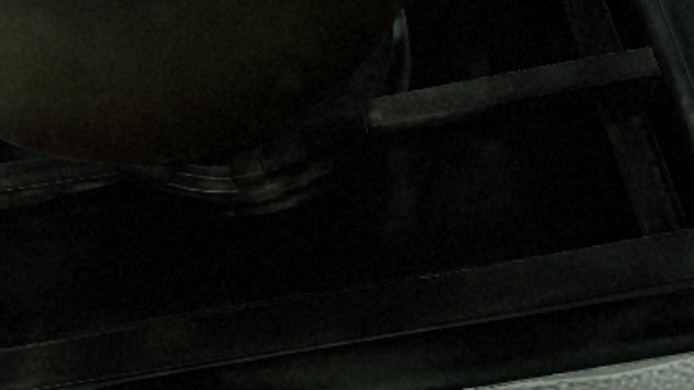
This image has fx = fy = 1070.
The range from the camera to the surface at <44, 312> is 0.356 m.
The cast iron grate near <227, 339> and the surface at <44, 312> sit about 0.094 m from each other.
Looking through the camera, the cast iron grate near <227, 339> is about 0.291 m away.
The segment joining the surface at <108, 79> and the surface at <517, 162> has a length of 0.164 m.
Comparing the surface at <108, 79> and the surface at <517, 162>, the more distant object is the surface at <517, 162>.
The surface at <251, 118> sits 0.291 m from the camera.
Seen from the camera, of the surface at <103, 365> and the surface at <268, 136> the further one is the surface at <268, 136>.
